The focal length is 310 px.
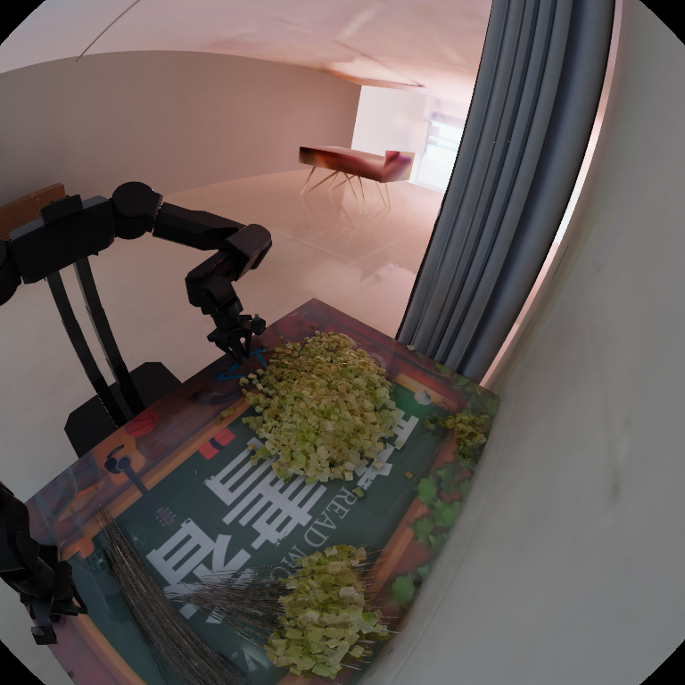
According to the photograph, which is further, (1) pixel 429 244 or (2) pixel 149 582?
(1) pixel 429 244

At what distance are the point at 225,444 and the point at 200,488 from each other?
0.12 metres

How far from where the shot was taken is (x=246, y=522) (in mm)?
495

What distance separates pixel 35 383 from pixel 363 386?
2.14m

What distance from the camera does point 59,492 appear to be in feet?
1.36

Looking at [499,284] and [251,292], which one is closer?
[499,284]

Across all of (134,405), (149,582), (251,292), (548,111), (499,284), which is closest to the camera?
(149,582)

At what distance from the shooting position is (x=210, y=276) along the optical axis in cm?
64.4

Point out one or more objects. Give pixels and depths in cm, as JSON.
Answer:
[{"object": "grey curtain", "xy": [525, 187], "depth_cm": 69.1}]

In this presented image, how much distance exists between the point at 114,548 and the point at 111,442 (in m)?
0.25

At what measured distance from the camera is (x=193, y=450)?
584 mm

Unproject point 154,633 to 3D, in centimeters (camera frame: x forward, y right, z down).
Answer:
(28.4, -30.9, 48.0)

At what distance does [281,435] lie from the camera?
0.64 metres

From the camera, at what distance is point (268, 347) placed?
2.831ft

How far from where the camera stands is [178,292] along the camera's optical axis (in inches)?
88.75

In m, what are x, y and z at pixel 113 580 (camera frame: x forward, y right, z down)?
(0.334, -0.409, 0.425)

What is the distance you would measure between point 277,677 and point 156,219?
3.277 feet

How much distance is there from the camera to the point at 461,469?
644 mm
